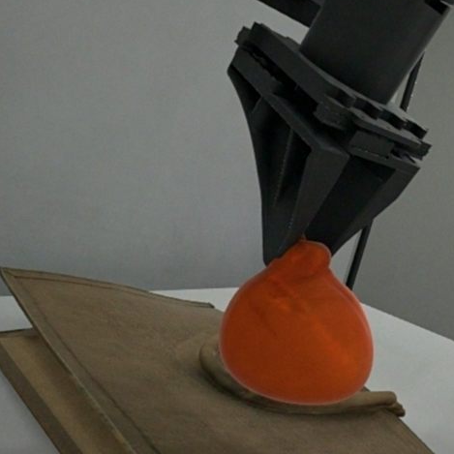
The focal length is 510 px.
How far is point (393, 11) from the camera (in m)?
0.230
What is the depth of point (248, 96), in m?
0.285
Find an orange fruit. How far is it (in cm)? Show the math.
Location: (323, 323)
Edges: (251, 277), (350, 396)
Apparent size = √((350 − 251)² + (396 − 277)²) = 155 px
Real size ≈ 7.6 cm
Depth = focal length × real size ÷ apparent size = 510 × 7.6 ÷ 155 = 25.0 cm
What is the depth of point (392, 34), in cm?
23.5
